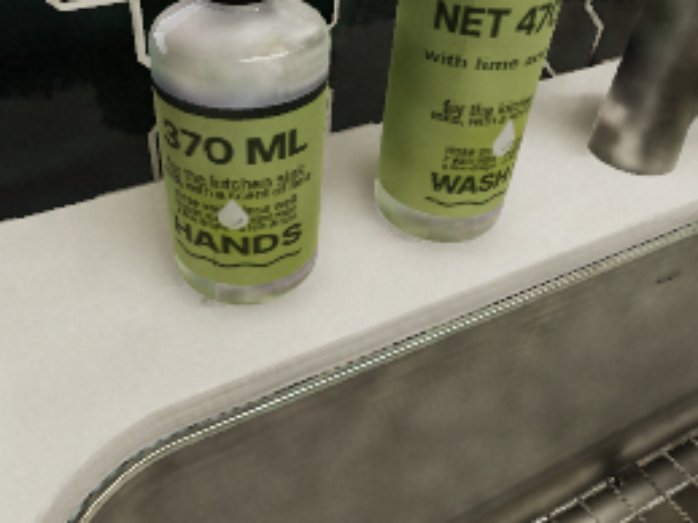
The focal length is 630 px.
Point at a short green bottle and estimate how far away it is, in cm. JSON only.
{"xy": [216, 106], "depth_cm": 21.1}
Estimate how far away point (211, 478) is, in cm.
26.3
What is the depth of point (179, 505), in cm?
26.1
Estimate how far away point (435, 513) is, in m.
0.373
